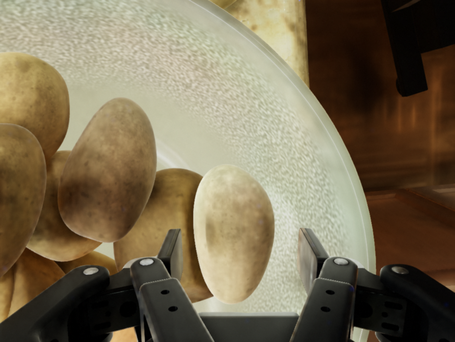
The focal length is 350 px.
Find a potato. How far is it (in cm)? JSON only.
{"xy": [219, 230], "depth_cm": 18.2}
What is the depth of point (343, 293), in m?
0.10
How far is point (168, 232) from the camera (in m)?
0.17
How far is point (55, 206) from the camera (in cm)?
19.0
